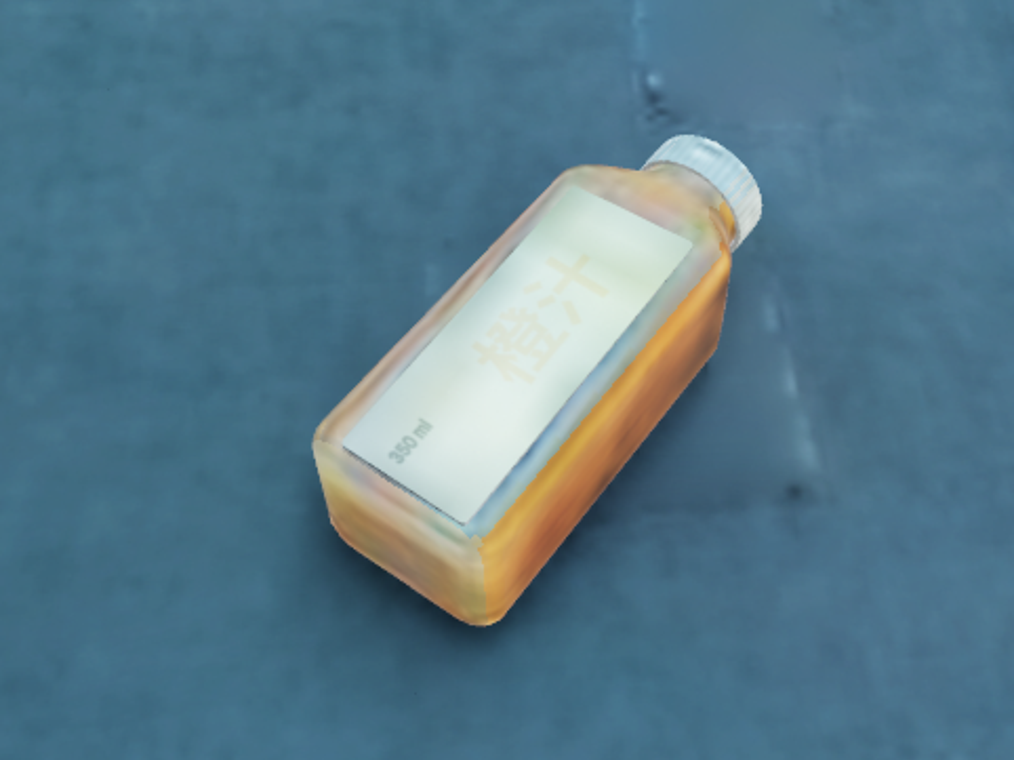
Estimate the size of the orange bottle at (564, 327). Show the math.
Physical span ≈ 14.8 cm
Edge pixels: (376, 564), (690, 170)
Apparent span = √((690 - 376)² + (564 - 170)²) = 504 px
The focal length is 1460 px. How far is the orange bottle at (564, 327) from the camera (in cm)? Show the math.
Depth = focal length × physical span / apparent span = 1460 × 14.8 / 504 = 42.9 cm
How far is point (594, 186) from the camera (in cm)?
42.4
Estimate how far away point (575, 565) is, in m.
0.42
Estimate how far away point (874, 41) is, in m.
0.55
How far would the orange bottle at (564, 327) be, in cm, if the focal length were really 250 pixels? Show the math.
Depth = focal length × physical span / apparent span = 250 × 14.8 / 504 = 7.3 cm
